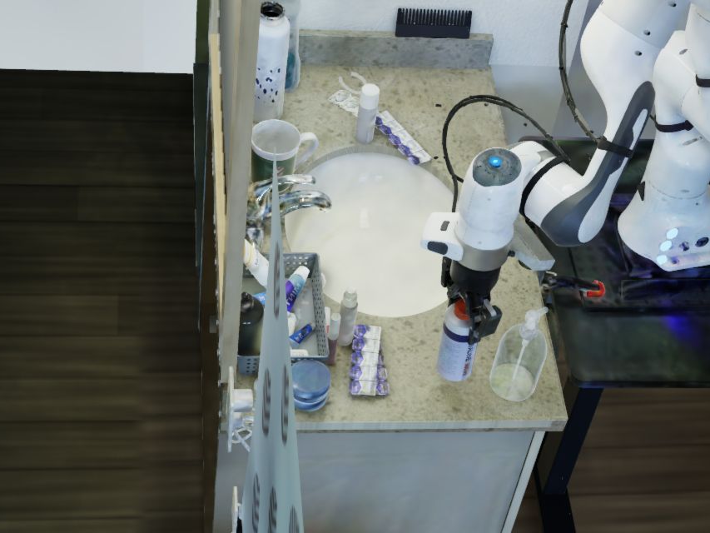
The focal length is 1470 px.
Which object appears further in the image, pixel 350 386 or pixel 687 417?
pixel 687 417

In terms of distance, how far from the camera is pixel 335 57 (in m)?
2.920

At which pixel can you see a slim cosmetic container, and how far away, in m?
(334, 326), 2.358 m

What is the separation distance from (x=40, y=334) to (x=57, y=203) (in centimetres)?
43.1

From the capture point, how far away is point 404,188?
283.5cm

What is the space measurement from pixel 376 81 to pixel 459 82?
0.167 metres

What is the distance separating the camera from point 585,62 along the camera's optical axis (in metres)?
2.080

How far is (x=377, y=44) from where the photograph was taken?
2905 mm

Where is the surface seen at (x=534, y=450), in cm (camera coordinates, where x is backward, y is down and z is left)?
(-251.5, 31.5, -30.7)

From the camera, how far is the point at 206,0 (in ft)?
13.034

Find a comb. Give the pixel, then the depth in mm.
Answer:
[404, 27], 2885 mm

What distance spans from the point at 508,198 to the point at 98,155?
2050 mm

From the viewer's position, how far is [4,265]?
11.861 ft

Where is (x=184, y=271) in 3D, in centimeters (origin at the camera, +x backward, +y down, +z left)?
(-366.2, 1.3, 42.3)

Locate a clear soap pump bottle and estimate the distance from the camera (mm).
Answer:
[519,361], 2342 mm

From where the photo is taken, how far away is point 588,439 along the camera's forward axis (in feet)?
11.305

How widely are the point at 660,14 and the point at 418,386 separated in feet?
2.430

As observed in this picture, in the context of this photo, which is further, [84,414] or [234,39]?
[84,414]

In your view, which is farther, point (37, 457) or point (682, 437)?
point (682, 437)

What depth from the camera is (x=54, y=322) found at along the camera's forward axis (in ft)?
11.522
